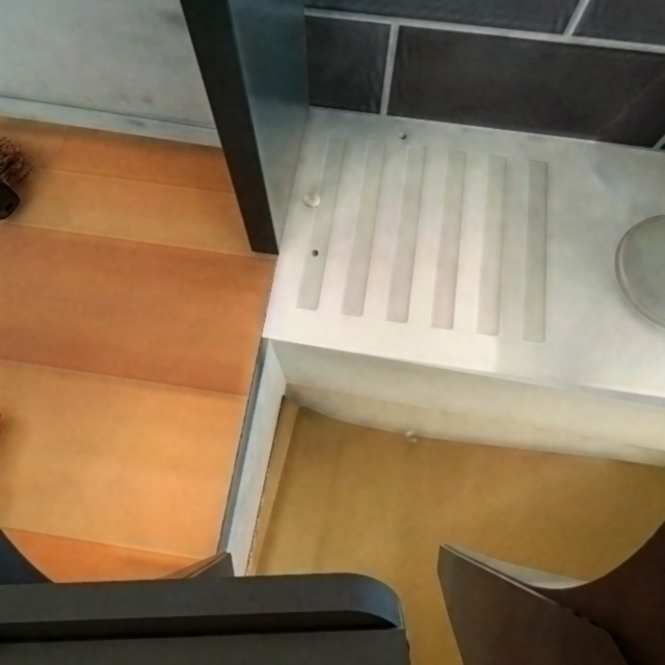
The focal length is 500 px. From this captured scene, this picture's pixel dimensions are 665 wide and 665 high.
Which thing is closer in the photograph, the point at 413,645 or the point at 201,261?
the point at 201,261

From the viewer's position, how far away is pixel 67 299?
21.1cm

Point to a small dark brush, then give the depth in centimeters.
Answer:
(6, 206), 21.8 centimeters

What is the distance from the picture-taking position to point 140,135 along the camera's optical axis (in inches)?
9.38

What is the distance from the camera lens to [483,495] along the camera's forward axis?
26.4 cm

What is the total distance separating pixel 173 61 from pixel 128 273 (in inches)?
3.42

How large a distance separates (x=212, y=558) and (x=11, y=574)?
0.284ft

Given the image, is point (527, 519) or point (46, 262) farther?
point (527, 519)

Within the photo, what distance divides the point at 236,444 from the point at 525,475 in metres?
0.164

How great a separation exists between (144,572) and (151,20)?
0.197 m

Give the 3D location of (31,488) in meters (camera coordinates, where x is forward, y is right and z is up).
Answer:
(0.187, -0.114, -0.059)

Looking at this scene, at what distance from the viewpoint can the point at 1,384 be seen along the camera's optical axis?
0.655ft

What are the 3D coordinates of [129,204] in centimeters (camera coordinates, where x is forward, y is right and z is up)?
(22.6, -9.3, 5.9)

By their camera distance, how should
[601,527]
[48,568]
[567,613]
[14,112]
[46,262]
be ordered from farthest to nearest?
[601,527]
[14,112]
[46,262]
[48,568]
[567,613]

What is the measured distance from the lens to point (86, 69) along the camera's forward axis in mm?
203

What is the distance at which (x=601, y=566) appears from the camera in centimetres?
25.4

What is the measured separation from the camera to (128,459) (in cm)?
19.1

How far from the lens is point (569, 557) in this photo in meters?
0.255
